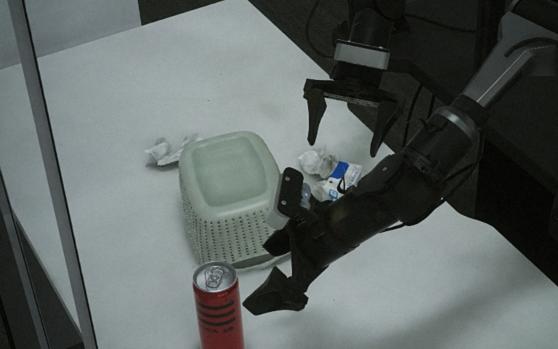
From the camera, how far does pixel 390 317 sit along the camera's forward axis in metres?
1.461

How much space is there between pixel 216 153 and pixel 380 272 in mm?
293

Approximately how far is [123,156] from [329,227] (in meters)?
0.631

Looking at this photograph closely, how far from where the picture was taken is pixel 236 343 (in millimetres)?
1374

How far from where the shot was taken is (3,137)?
182.0 centimetres

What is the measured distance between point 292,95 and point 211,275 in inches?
24.00

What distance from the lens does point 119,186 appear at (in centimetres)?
170.4

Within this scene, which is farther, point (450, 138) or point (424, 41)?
point (424, 41)

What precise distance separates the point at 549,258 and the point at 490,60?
825mm

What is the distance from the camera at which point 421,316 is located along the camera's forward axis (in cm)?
146.0

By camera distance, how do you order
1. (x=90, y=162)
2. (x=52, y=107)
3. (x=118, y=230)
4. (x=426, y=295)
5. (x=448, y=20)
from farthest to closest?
(x=448, y=20) > (x=52, y=107) > (x=90, y=162) > (x=118, y=230) > (x=426, y=295)

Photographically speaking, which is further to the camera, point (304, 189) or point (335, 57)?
point (335, 57)

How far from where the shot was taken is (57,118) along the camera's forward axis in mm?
1855

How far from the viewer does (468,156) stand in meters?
2.927

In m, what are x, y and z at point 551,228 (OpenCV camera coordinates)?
(0.393, 0.078, 1.578)

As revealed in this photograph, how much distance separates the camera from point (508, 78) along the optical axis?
1193mm

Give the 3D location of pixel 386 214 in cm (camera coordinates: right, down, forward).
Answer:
(11.6, 4.4, 118.9)
